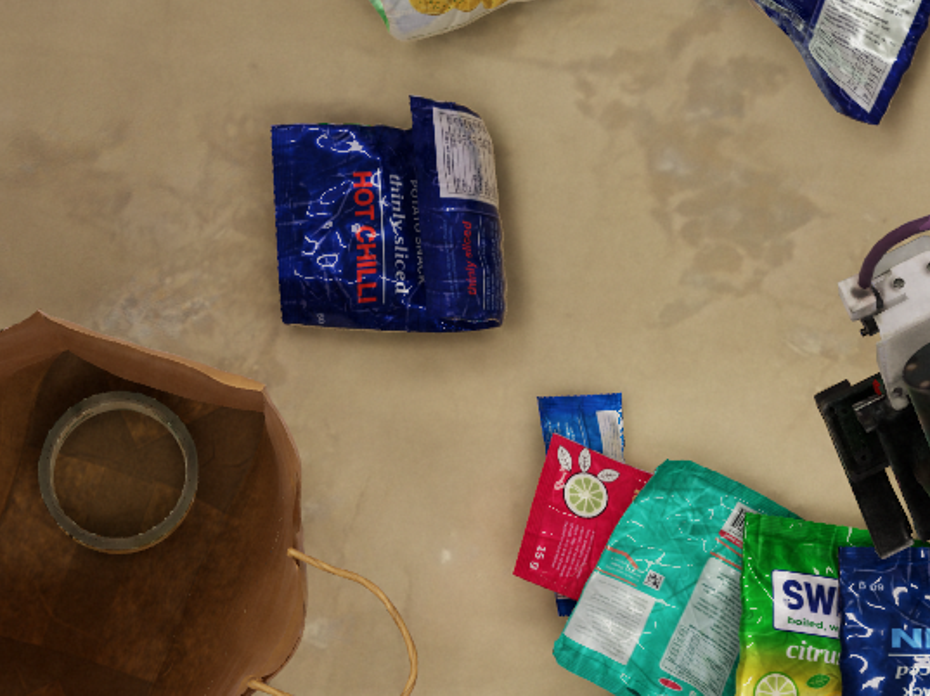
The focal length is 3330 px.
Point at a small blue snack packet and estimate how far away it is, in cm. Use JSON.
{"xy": [603, 431], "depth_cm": 193.2}
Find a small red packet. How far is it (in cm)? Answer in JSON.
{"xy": [561, 549], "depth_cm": 189.3}
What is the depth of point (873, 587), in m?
1.879
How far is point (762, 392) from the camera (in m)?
1.946
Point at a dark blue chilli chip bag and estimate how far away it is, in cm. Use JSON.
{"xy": [366, 244], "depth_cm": 193.5}
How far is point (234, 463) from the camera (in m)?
1.939
